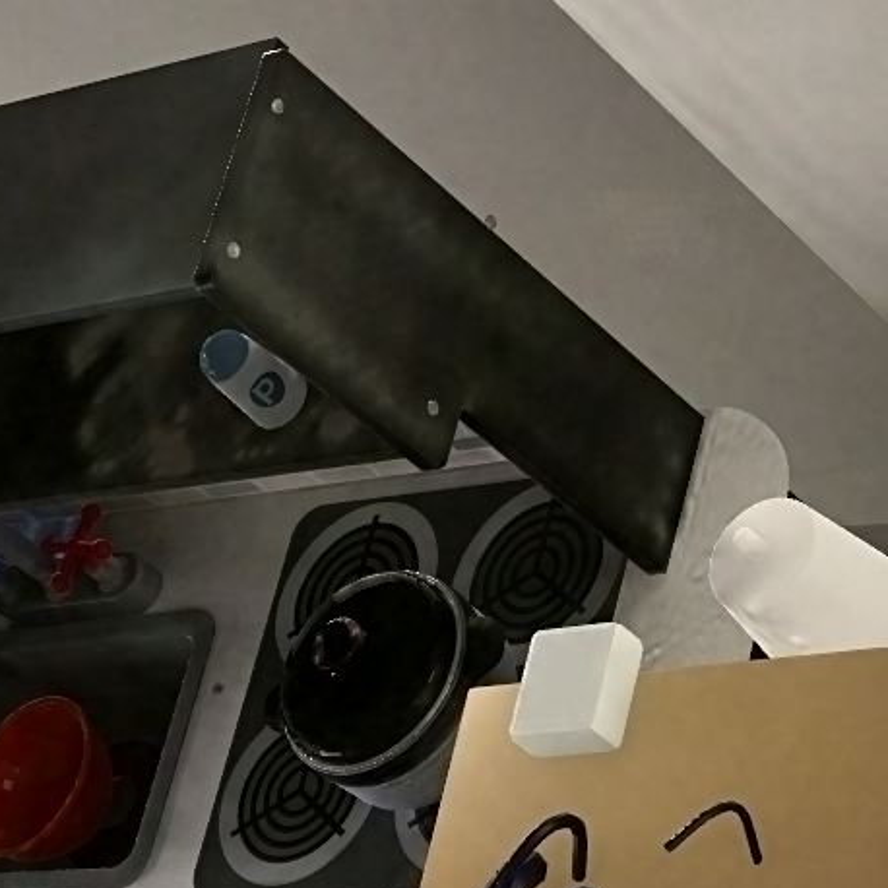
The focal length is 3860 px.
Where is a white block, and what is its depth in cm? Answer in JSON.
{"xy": [574, 673], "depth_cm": 136.8}
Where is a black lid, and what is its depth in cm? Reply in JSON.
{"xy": [404, 656], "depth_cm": 206.4}
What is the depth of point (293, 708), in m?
2.104
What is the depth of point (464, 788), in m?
1.405
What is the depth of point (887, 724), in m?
1.286
